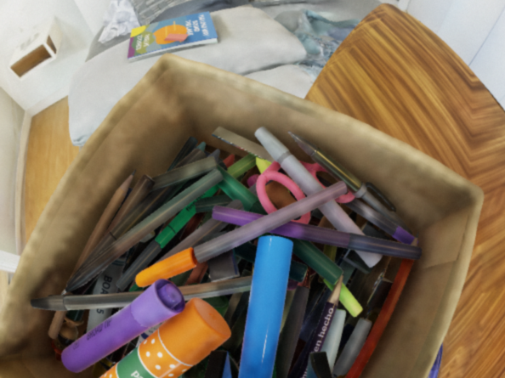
**What's the remaining forward stroke to the purple broad marker seen at x=111, y=335 in metres? Answer in JSON.**
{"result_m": 0.009}

**Ignoring left-right and up-down, how far ahead of the fingers along the gripper's axis is the orange-capped pen seen at x=271, y=219 in metres? Answer in JSON.**
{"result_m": 0.047}

**Where does the purple broad marker seen at x=111, y=335 sit, left or right, with respect to the gripper? Answer in JSON.**
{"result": "left"}

**Is the flat beige-grey strip seen at x=230, y=138 left or right of the gripper, and by how much in metres? Answer in JSON. Positive means right.**
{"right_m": -0.028}

